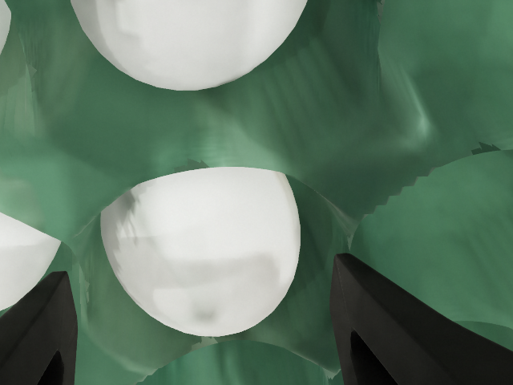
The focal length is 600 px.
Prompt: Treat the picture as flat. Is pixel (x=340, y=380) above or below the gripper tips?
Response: Below.

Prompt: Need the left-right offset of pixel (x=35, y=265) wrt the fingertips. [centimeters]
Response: Left by 3.4 centimeters.

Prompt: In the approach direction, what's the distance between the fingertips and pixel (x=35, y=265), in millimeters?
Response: Approximately 10 millimeters.

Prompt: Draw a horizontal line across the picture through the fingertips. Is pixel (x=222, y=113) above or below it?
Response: Above.

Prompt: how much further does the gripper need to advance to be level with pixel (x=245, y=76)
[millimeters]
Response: Approximately 23 millimeters.

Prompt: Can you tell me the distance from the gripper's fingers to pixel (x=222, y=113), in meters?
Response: Approximately 0.033 meters.

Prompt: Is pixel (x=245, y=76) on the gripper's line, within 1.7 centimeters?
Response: No.

